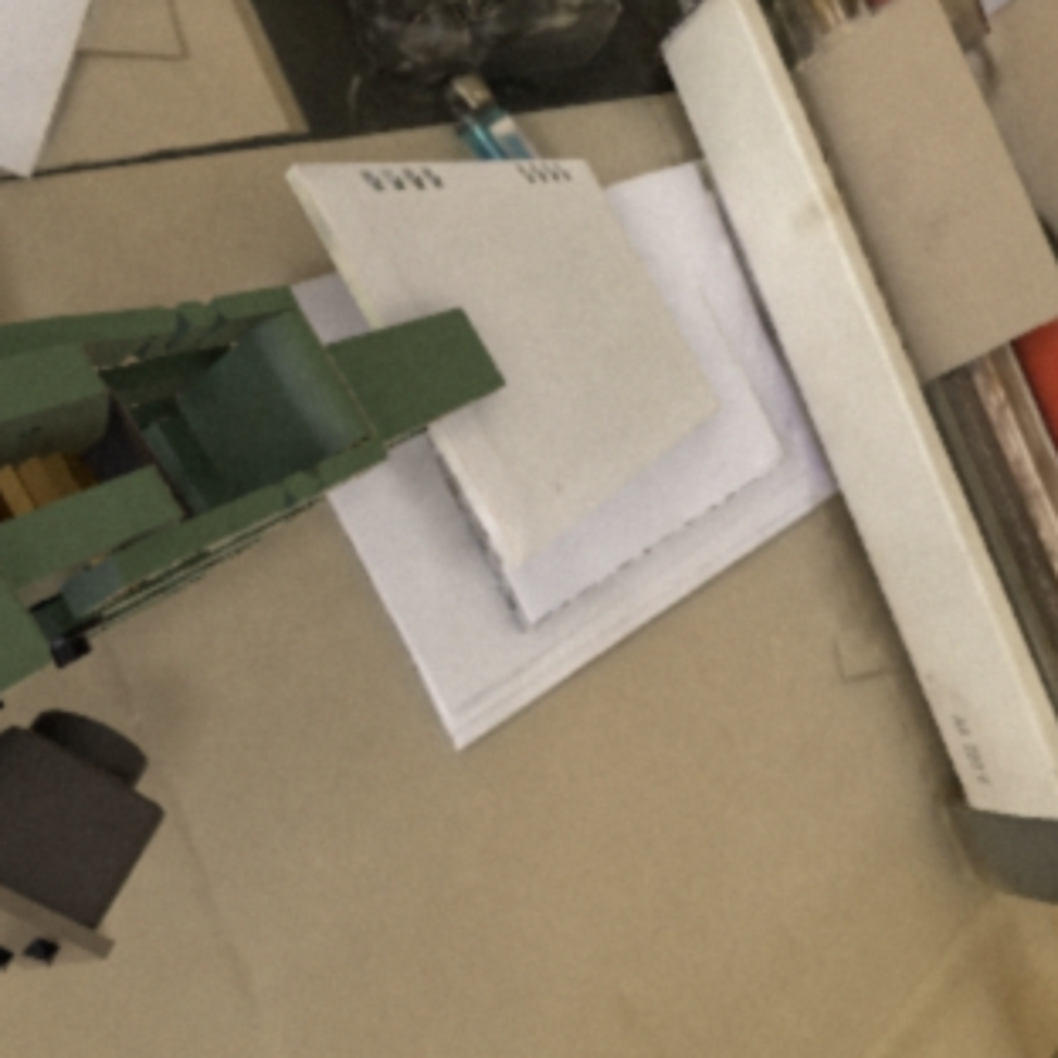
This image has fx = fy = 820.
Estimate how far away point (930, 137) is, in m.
0.327
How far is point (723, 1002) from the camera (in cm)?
28.5
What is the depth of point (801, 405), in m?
0.376
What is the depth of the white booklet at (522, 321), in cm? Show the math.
Physical size ≈ 11.1 cm
Opposite edges: (432, 162), (617, 489)
Size in pixels = sqrt((617 - 432)^2 + (489 - 162)^2) = 376 px
Depth = focal length * physical size / size in pixels = 820 * 11.1 / 376 = 24.2 cm
